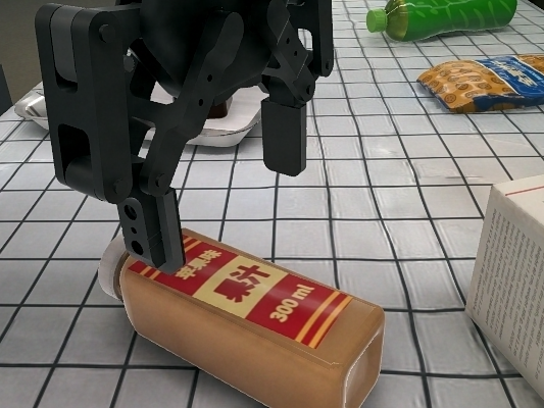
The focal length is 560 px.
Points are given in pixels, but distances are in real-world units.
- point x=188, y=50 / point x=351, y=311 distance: 13.8 cm
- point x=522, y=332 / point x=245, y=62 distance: 18.8 cm
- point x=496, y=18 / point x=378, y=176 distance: 47.1 cm
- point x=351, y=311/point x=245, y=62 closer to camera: Point x=245, y=62
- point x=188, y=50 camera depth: 19.1 cm
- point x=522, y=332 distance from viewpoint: 28.0 cm
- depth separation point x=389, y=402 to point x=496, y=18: 52.7 cm
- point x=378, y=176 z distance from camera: 46.5 cm
